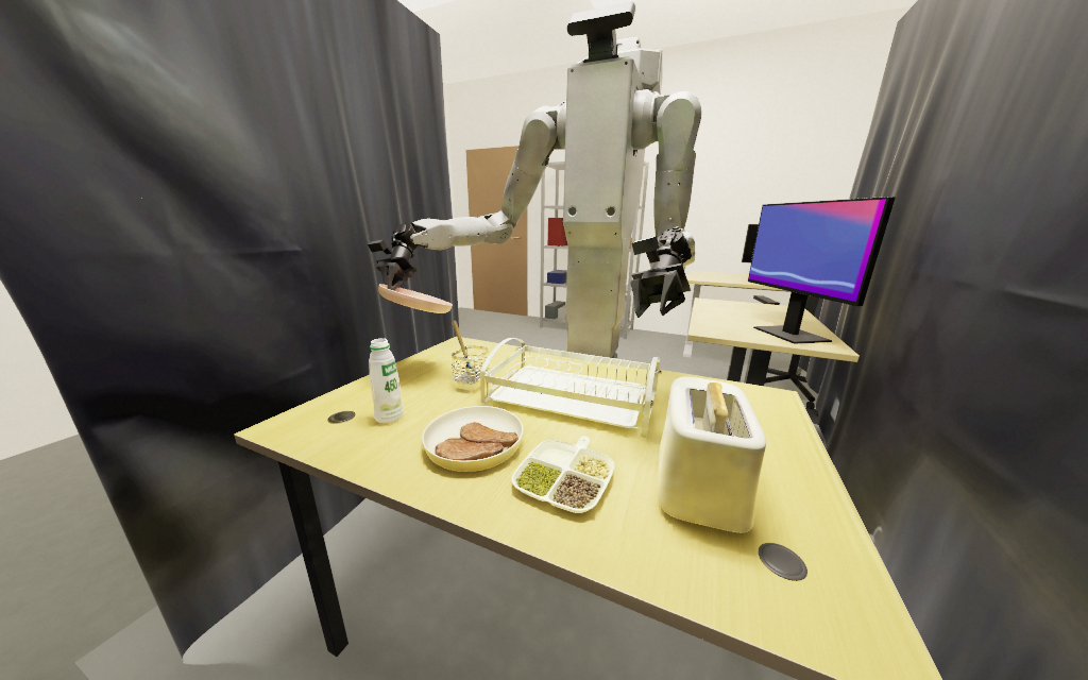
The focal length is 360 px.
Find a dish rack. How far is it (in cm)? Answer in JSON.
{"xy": [649, 394], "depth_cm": 77.7}
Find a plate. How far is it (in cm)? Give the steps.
Position in the image: (439, 427)
Edges: (422, 438), (521, 438)
Span in pixels = 521 - 422 = 99 px
Physical span: about 20.9 cm
Distance = focal length * physical span / span in pixels = 360 * 20.9 / 99 = 76.0 cm
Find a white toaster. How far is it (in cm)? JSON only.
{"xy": [690, 481], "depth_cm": 54.1}
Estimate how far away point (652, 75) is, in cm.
109.7
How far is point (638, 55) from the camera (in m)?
1.056
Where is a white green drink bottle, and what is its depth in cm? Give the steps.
Position in the image: (390, 410)
Edges: (379, 338), (390, 422)
Span in pixels = sqrt((390 - 379)^2 + (422 - 338)^2) = 85 px
Physical span: about 19.9 cm
Distance = focal length * physical span / span in pixels = 360 * 19.9 / 85 = 84.3 cm
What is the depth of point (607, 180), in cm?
104.3
